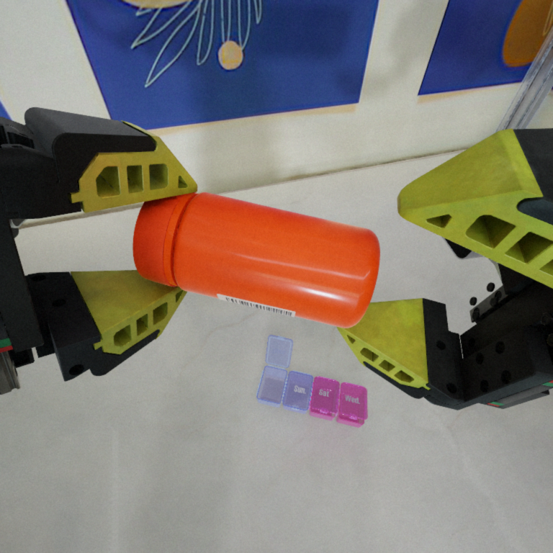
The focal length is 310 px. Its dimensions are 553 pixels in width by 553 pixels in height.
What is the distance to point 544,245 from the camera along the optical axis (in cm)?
9.3

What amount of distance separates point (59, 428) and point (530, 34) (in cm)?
95.9

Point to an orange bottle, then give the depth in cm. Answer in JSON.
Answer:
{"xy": [237, 263], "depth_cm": 13.8}

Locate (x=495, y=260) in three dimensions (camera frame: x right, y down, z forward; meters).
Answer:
(0.073, -0.005, 0.103)

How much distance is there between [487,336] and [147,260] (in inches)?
7.25

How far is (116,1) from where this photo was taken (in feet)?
1.230

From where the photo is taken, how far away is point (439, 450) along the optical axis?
318 millimetres

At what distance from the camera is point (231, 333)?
1.324 ft

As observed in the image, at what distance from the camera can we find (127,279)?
0.566 feet

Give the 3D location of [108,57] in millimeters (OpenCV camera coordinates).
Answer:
(-225, -292, 412)

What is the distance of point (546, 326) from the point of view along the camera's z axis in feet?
0.473

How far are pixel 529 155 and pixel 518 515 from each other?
350mm

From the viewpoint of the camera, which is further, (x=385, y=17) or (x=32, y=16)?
(x=385, y=17)

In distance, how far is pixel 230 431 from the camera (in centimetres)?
32.8

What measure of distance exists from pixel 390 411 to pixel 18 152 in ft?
1.223

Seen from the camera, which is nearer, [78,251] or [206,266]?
[206,266]

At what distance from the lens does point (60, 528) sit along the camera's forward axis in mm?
276

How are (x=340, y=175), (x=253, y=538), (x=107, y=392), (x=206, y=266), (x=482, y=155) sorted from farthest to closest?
(x=340, y=175)
(x=107, y=392)
(x=253, y=538)
(x=206, y=266)
(x=482, y=155)
